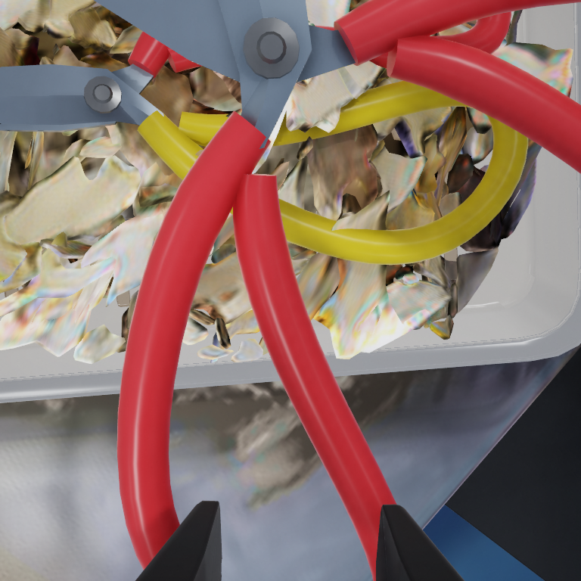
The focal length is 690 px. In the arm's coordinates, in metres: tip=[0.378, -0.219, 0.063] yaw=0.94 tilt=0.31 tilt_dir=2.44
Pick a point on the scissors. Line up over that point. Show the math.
Scissors: at (259, 54)
Where the gripper would land: (287, 333)
Gap right in the picture: about -0.007 m
Gap up in the picture: about 0.073 m
Picture right, in the arm's axes = (cos(yaw), sin(yaw)) = (cos(0.94), sin(0.94)) = (0.590, 0.808)
Picture up, in the arm's axes = (-sin(yaw), cos(yaw)) = (-0.808, 0.590)
Move = gap right * picture right + gap up * picture up = -0.007 * (0.590, 0.808) + 0.073 * (-0.808, 0.590) = (-0.063, 0.037) m
New position = tip + move = (0.378, -0.219) + (-0.063, 0.037) = (0.315, -0.182) m
Distance to move = sqrt((-0.063)^2 + 0.037^2) = 0.073 m
Already lined up (within 0.02 m)? 0.073 >= 0.02, so no
